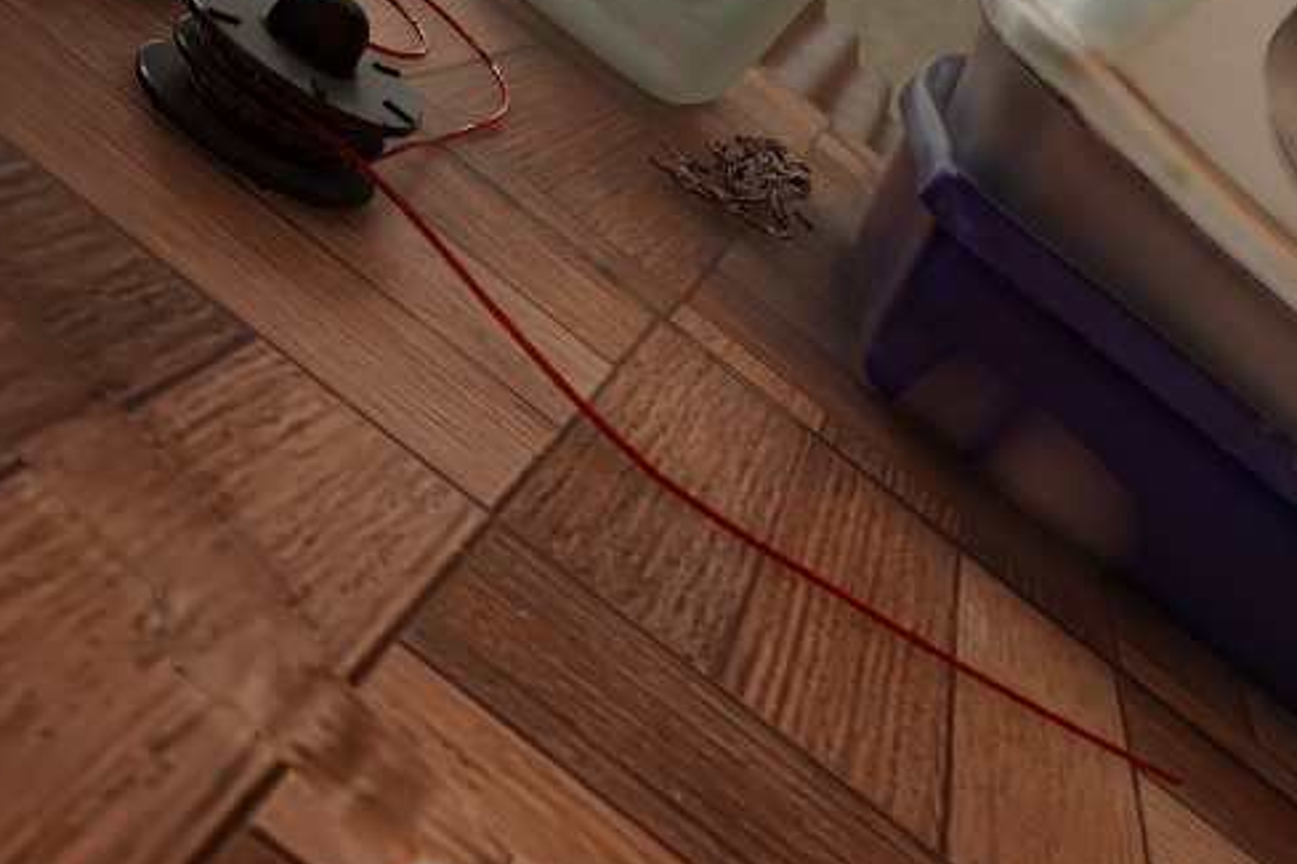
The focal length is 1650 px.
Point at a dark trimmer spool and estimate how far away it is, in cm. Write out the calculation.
Location: (245, 38)
Edges: (187, 16), (385, 145)
Size in the image = √((385 - 187)² + (145 - 16)²) = 236 px
Physical size ≈ 4.8 cm
Depth = focal length · physical size / size in the image = 1650 · 4.8 / 236 = 33.6 cm
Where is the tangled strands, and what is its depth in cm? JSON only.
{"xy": [708, 190], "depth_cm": 54.4}
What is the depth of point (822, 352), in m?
0.498
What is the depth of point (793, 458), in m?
0.404
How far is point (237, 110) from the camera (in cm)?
33.2
